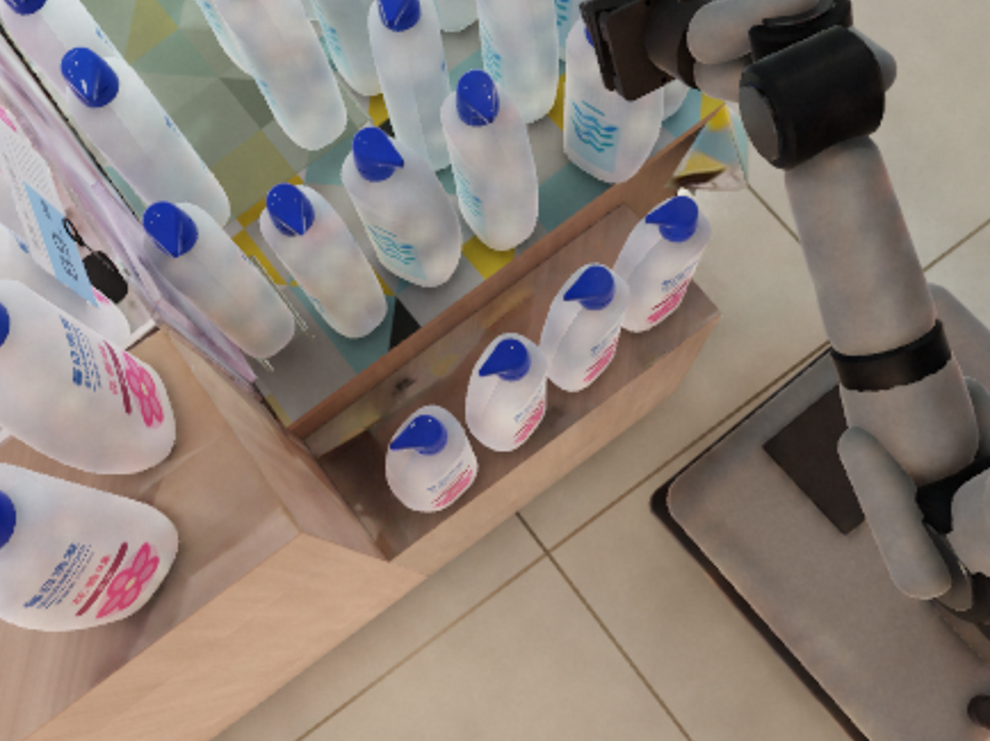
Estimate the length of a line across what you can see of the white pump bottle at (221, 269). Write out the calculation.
Physical size ≈ 6.0 cm
Endpoints: (189, 302), (241, 250)
Size in pixels = √((241 − 189)² + (302 − 250)²) = 74 px
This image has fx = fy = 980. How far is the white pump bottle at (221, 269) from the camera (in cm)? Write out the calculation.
Depth = focal length × physical size / size in pixels = 980 × 6.0 / 74 = 79.5 cm
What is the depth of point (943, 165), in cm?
150.9
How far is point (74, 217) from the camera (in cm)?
82.2
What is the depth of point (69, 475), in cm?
73.4
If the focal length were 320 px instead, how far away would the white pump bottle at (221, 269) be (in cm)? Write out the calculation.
Depth = focal length × physical size / size in pixels = 320 × 6.0 / 74 = 25.9 cm
